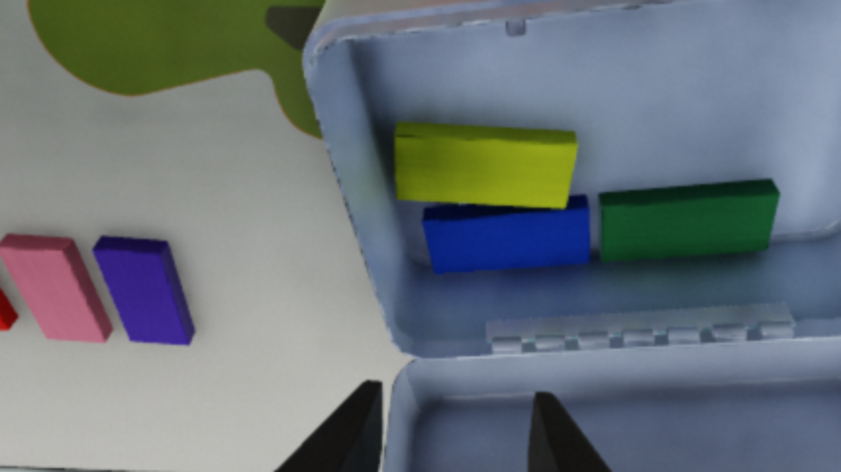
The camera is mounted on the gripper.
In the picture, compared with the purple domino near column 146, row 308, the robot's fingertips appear lower.
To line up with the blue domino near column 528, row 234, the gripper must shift right.
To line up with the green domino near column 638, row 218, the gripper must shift right.
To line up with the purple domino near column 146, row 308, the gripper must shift left.
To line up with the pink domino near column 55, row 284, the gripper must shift left.
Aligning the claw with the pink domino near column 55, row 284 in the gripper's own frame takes 131 mm left and 31 mm down.
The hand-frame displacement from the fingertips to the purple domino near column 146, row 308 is 105 mm left, 41 mm down and 85 mm forward.
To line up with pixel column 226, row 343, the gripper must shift left.
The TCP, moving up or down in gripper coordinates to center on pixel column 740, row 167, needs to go 17 mm up.
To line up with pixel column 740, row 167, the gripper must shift right.
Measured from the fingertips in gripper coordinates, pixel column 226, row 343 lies 88 mm left, 65 mm down and 98 mm forward.
